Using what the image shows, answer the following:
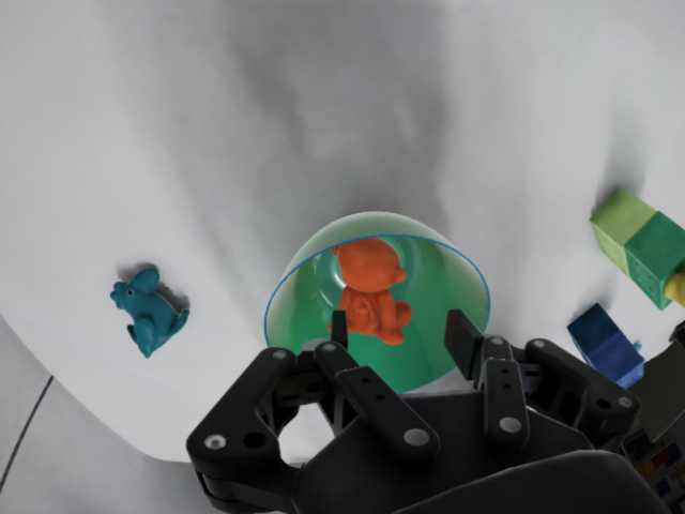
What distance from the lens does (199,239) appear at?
258 millimetres

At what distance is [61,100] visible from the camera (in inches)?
6.96

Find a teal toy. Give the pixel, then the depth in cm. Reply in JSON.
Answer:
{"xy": [149, 329], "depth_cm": 24.9}

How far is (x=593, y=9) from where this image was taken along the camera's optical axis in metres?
0.150

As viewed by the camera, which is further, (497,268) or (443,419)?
(497,268)

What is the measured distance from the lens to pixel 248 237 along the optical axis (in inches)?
10.19

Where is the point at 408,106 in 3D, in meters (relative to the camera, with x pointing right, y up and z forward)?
(0.046, 0.105, 0.206)

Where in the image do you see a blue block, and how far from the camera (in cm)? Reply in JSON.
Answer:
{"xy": [599, 321], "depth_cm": 30.8}

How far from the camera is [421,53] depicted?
185mm

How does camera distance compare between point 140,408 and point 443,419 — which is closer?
point 443,419

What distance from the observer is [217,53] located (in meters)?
0.179

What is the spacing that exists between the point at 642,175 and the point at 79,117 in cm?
53.5

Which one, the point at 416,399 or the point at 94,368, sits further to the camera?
the point at 94,368

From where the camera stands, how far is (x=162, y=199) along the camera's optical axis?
0.236 metres

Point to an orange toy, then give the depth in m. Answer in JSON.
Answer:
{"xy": [364, 313], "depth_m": 0.248}

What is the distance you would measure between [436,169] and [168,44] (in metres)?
0.219

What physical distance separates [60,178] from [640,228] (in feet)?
1.738

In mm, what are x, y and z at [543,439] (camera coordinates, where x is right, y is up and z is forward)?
(54, -49, 66)

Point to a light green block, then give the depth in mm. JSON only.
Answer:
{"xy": [617, 230], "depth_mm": 225}

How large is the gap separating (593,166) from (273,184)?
284 millimetres

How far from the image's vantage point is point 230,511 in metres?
0.067
